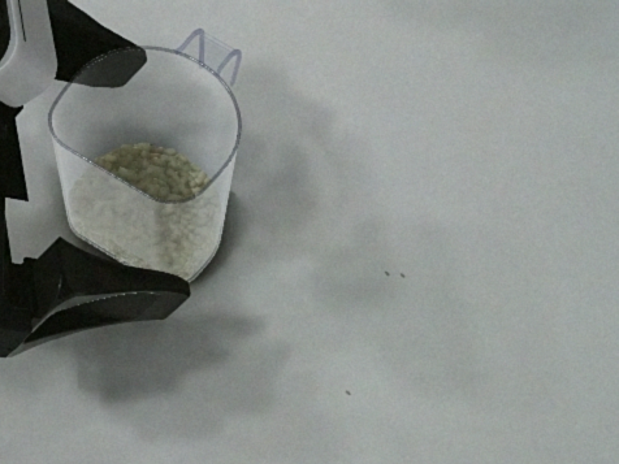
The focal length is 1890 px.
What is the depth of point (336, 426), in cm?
73.6
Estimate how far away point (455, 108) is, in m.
0.81
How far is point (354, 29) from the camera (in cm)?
82.5
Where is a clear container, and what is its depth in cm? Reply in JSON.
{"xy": [117, 112], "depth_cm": 75.7}
